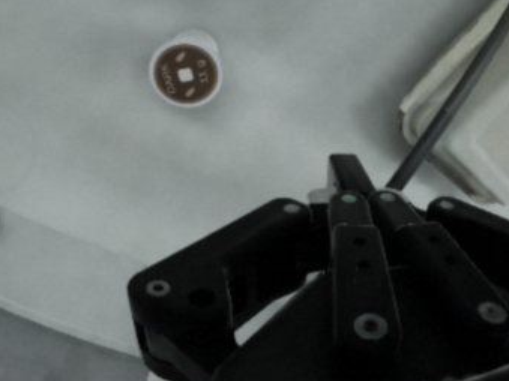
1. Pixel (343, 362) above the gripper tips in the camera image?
no
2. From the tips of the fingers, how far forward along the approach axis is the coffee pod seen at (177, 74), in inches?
4.4 in
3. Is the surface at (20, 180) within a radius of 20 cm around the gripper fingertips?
no
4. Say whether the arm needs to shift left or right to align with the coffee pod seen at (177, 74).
left
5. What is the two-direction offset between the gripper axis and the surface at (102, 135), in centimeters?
16.7 cm left, 4.2 cm down
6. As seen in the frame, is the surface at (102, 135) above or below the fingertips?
above
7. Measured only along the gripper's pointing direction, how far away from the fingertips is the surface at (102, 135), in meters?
0.171 m
